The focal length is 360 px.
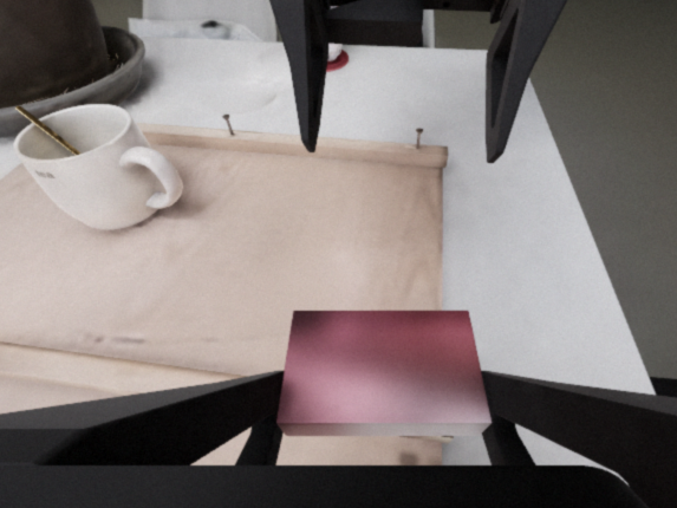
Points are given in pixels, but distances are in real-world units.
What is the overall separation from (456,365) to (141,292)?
10.77 inches

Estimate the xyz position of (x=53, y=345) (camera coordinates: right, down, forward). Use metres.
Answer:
(-0.202, 0.065, 0.273)

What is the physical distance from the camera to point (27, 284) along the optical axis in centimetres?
31.1

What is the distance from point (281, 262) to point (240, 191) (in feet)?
0.35

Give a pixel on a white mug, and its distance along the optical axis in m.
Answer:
[134,178], 0.314 m

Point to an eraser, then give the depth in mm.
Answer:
[398, 378], 101 mm

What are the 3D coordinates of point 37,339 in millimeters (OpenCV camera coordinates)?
(-216, 62, 278)

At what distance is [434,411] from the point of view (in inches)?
3.71

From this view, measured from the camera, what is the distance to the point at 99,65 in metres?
0.51

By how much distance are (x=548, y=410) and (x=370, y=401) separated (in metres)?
0.05

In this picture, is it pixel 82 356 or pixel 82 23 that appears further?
pixel 82 23

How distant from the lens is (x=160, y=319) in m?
0.28

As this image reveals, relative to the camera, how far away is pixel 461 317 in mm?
112

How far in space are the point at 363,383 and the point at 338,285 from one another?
188mm

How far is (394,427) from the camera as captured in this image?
0.10 metres

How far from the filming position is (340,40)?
0.20 meters

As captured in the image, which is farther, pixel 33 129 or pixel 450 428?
pixel 33 129

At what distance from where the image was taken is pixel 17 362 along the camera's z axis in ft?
0.82

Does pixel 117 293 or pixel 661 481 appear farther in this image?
pixel 117 293
